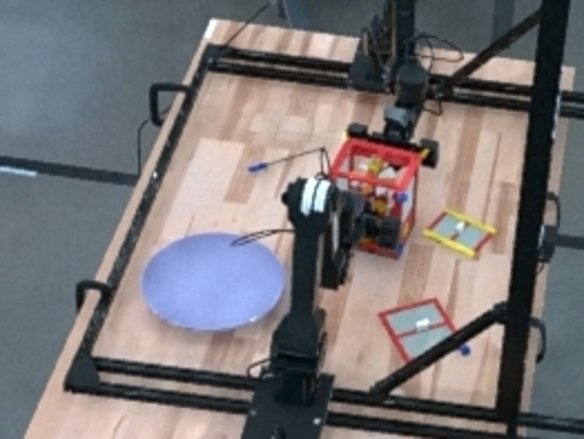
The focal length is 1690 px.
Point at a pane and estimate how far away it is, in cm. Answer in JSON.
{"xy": [458, 239], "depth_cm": 320.4}
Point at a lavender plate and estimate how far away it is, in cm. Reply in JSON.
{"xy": [199, 270], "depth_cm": 306.8}
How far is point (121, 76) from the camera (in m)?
4.73
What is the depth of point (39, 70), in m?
4.72
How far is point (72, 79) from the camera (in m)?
4.70
